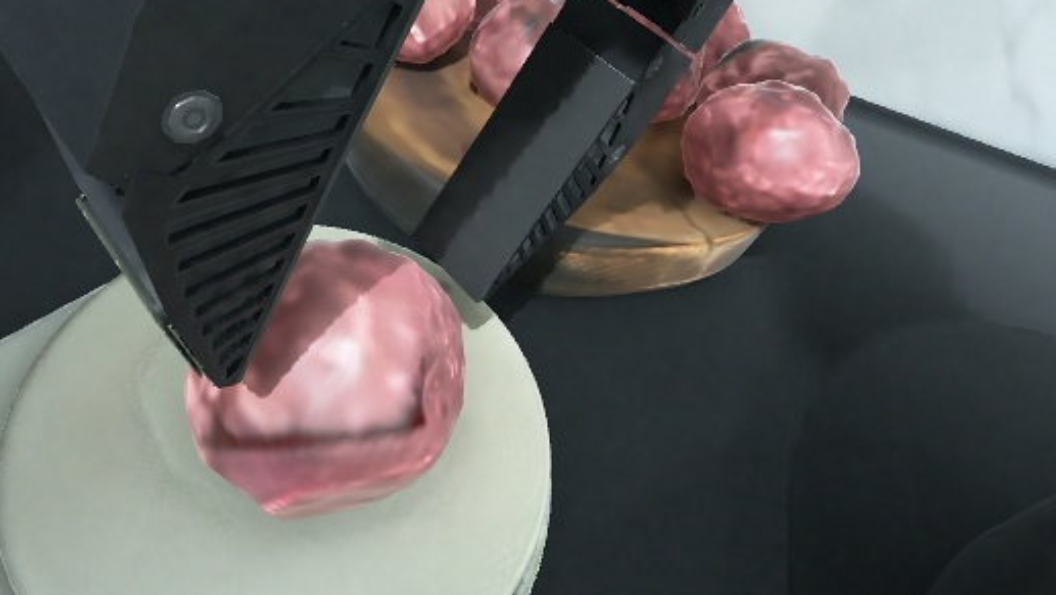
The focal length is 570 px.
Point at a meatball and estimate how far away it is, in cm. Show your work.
Location: (736, 135)
Opposite edges: (760, 81), (779, 222)
Size in the image = sqrt((779 - 760)^2 + (222 - 81)^2) = 142 px
Actual size ≈ 6.3 cm
Depth = focal length * actual size / size in the image = 570 * 6.3 / 142 = 25.3 cm
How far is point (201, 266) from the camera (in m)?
0.07
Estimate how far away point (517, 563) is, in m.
0.14
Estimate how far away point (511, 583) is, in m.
0.14
